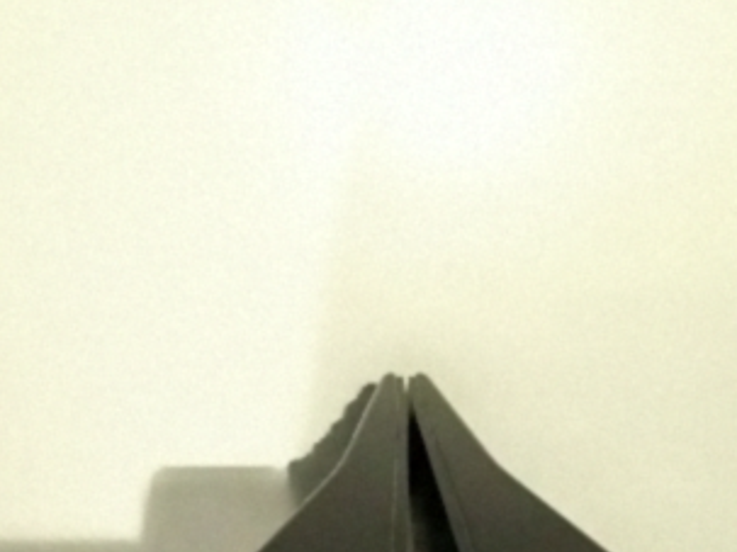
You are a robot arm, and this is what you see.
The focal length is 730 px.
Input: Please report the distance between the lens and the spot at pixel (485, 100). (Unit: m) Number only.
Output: 0.131
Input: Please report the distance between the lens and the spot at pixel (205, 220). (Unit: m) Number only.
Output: 0.133
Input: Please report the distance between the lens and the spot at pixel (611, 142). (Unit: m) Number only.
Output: 0.132
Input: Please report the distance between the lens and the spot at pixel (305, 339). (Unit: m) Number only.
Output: 0.135
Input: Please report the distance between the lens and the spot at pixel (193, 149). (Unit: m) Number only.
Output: 0.132
